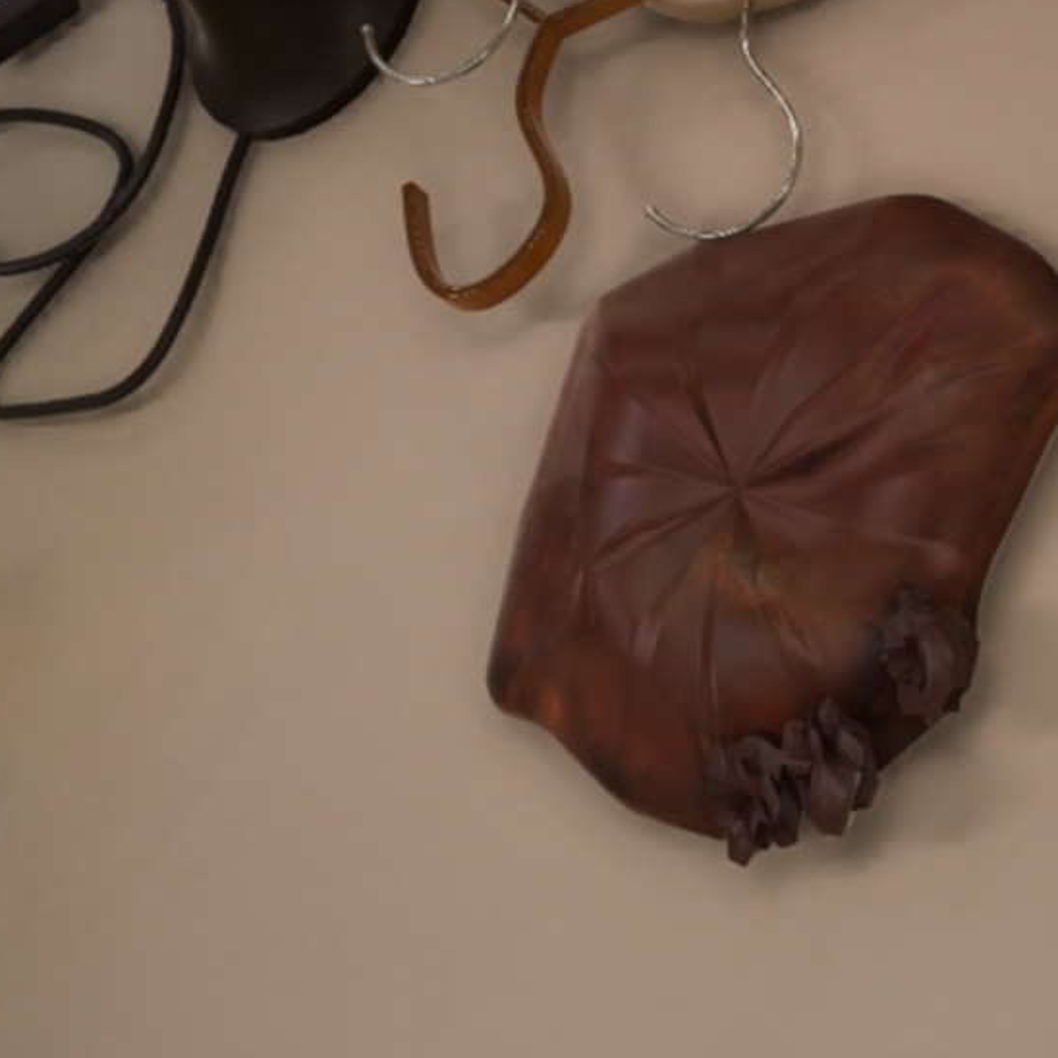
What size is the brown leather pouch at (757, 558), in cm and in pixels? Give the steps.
Actual size: about 16.6 cm
Edge pixels: (661, 824), (889, 195)
Size in the image = sqrt((889 - 661)^2 + (824 - 195)^2) = 669 px
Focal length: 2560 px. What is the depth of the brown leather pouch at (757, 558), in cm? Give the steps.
Distance = focal length * actual size / size in the image = 2560 * 16.6 / 669 = 63.5 cm
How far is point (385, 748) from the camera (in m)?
0.69
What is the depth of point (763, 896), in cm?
60.4
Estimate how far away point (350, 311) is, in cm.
76.0
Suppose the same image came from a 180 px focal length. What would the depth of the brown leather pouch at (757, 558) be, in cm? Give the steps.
Distance = focal length * actual size / size in the image = 180 * 16.6 / 669 = 4.5 cm
